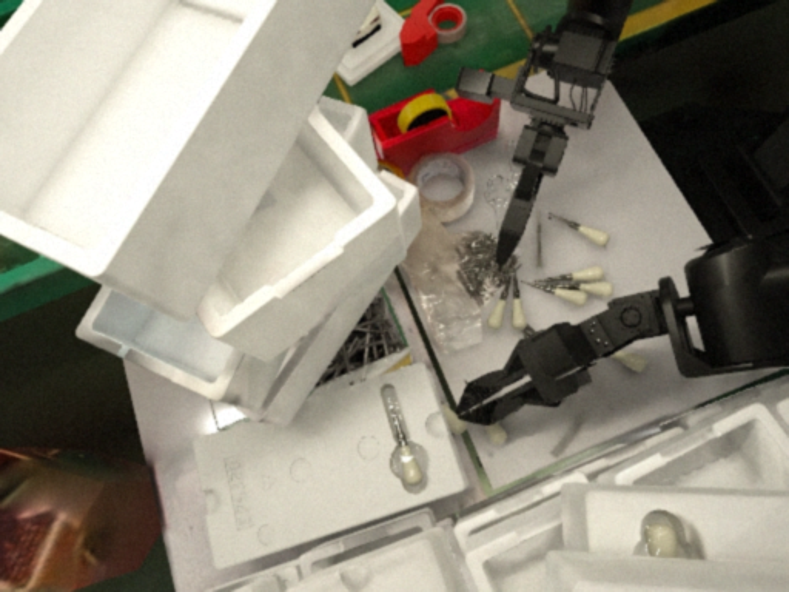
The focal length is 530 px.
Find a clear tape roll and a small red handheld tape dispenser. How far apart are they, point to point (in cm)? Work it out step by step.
Clear tape roll: at (447, 207), depth: about 81.3 cm
Small red handheld tape dispenser: at (418, 33), depth: about 92.9 cm
Gap across the image: about 32.8 cm
Depth gap = 92.9 - 81.3 = 11.6 cm
Distance = sqrt(gap across the image^2 + depth gap^2) = sqrt(32.8^2 + 11.6^2) = 34.8 cm
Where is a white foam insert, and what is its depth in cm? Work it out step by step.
Pixel: (310, 495)
Edge pixels: (206, 504), (448, 424)
Size in the image = sqrt((448 - 206)^2 + (504 - 424)^2) = 255 px
True size: about 33.2 cm
Depth = focal length * true size / size in the image = 530 * 33.2 / 255 = 69.0 cm
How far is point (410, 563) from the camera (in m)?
0.52
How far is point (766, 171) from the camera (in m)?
1.19
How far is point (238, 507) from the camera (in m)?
0.67
